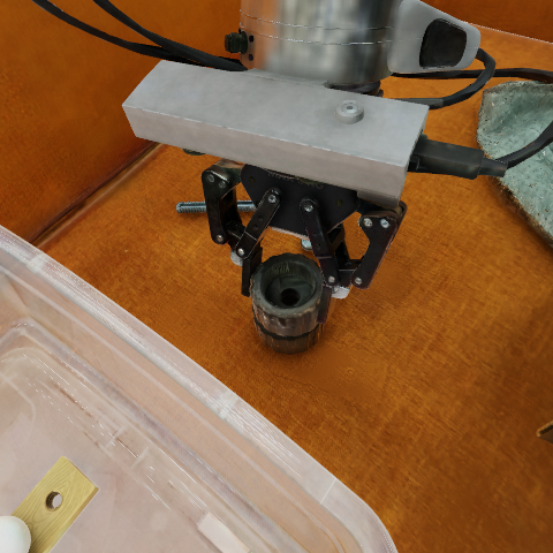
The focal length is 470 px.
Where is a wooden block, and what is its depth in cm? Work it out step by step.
Location: (52, 521)
Edges: (31, 490), (71, 525)
Size in the image = √((71 - 31)² + (525 - 490)²) = 53 px
Real size ≈ 4.1 cm
Depth = focal length × real size / size in the image = 470 × 4.1 / 53 = 36.4 cm
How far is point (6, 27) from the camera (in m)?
0.404
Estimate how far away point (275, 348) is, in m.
0.395
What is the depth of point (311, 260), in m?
0.366
